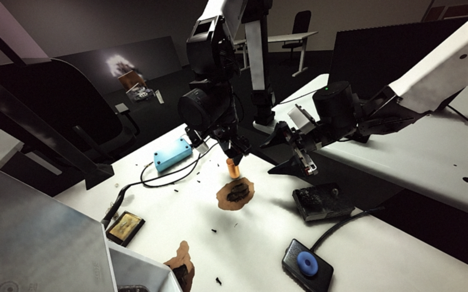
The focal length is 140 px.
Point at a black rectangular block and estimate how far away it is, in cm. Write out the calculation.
Position in the image: (311, 206)
Edges: (297, 205), (347, 197)
Apparent size = sqrt((347 - 297)**2 + (205 - 197)**2) = 51 px
Physical size ~ 10.9 cm
Depth = focal length * physical size / apparent size = 140 * 10.9 / 51 = 29.9 cm
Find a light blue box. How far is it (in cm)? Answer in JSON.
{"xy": [169, 155], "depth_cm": 49.5}
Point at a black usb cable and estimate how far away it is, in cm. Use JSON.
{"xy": [359, 214], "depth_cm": 30.0}
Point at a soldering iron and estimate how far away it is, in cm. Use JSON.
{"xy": [111, 211], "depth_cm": 30.9}
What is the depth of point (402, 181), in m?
0.34
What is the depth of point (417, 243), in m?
0.26
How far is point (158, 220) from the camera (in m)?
0.36
